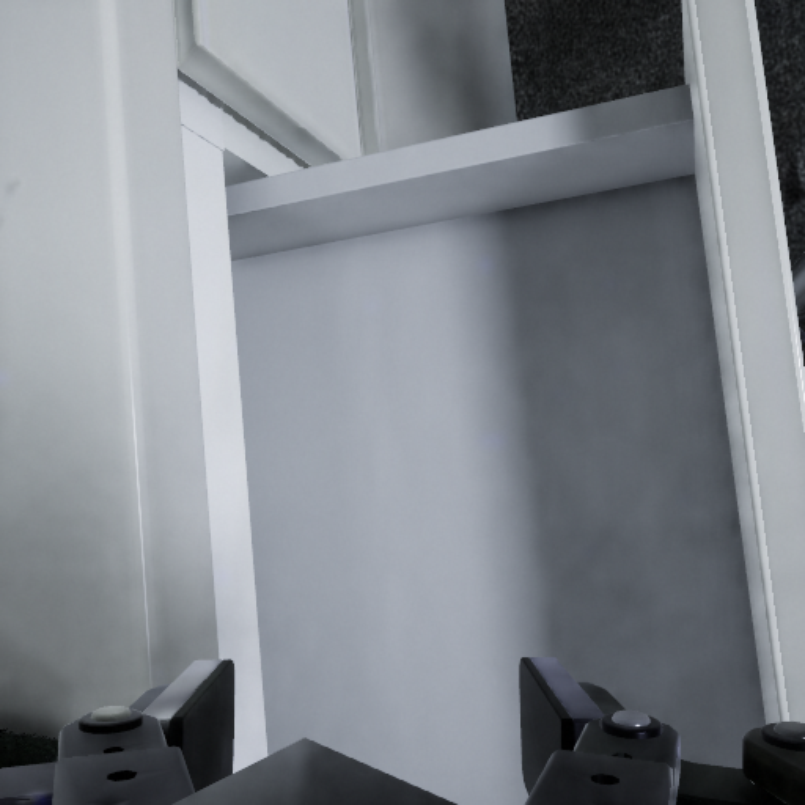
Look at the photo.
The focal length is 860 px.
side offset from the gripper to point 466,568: right: 0.03 m
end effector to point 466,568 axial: 0.25 m
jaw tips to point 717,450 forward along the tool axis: 0.21 m
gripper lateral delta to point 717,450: right: 0.14 m
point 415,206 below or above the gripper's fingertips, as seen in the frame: above
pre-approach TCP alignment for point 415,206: right: 0.01 m / up: 0.16 m
